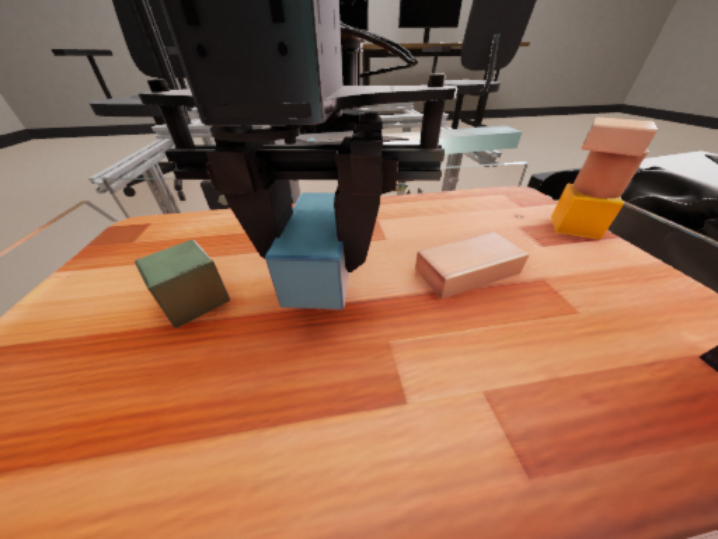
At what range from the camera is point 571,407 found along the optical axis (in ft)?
0.343

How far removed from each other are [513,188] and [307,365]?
272mm

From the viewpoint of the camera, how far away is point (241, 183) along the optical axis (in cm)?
9.2

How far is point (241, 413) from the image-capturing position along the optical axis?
10.4 cm

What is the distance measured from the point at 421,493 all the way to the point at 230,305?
124mm

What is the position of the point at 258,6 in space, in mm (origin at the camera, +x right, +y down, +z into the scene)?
(-18, -48, 49)

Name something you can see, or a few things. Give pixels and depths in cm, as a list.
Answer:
- blue block (312, 253): 10.1 cm
- natural wood block (480, 260): 15.4 cm
- wooden cylinder (610, 169): 17.3 cm
- yellow block (574, 212): 19.3 cm

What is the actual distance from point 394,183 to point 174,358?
12.5cm

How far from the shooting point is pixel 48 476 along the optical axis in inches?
3.51

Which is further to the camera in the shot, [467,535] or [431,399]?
[431,399]

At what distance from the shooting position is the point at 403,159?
9.2 centimetres

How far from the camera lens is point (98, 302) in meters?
0.153

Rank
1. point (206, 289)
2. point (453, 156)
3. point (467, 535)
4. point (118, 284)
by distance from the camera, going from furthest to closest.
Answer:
1. point (453, 156)
2. point (118, 284)
3. point (206, 289)
4. point (467, 535)

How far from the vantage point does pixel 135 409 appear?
0.106 m

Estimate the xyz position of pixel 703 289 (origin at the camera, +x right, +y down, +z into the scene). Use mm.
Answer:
(201, 12, 155)

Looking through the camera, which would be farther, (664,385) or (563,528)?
(664,385)

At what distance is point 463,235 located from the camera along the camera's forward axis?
206 mm
